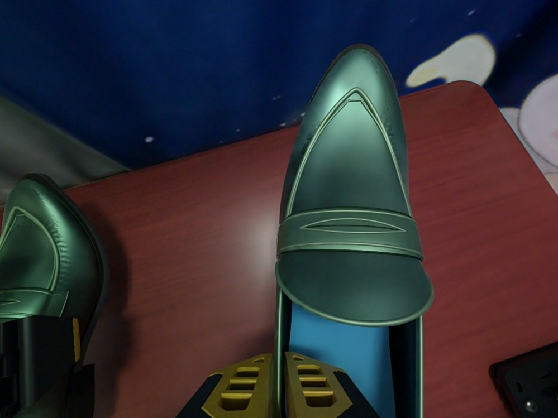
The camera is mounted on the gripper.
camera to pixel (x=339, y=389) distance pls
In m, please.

roughly 0.080 m

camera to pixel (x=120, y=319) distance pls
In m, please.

roughly 0.293 m

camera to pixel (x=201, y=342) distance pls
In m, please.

roughly 0.281 m

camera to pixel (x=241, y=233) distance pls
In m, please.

roughly 0.318 m

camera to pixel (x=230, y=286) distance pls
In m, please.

roughly 0.299 m

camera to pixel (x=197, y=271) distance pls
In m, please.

roughly 0.306 m

